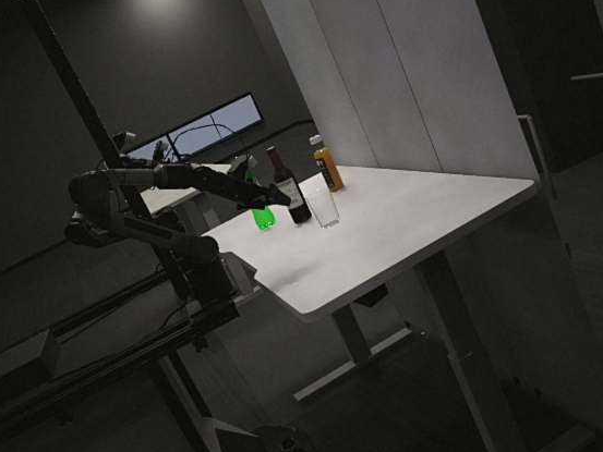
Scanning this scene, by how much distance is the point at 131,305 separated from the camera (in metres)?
1.962

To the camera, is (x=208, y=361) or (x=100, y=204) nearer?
(x=100, y=204)

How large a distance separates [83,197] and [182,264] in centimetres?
76.3

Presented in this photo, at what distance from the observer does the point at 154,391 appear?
5.383ft

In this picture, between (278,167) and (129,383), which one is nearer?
(129,383)

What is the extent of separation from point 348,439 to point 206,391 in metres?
0.996

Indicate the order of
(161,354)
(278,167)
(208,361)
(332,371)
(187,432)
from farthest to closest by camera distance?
(208,361)
(332,371)
(278,167)
(187,432)
(161,354)

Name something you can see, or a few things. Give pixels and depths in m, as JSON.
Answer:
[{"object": "orange juice bottle", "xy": [328, 174], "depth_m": 2.115}, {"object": "transparent cup", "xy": [327, 214], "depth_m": 1.764}, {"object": "wine bottle", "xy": [280, 176], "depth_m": 1.916}]

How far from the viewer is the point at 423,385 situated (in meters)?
2.262

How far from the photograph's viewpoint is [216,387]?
9.682ft

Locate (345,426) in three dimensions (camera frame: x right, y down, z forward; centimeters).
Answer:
(15.1, 69.3, 223.0)

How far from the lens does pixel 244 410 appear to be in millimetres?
2639

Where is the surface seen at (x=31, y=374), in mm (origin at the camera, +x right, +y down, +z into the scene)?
(-686, 376, 1626)

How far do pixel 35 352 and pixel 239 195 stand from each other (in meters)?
0.693

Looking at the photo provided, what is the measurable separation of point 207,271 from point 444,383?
111.0 centimetres

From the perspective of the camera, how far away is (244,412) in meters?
2.622

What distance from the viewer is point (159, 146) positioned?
2010 mm

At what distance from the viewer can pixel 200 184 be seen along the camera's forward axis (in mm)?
1467
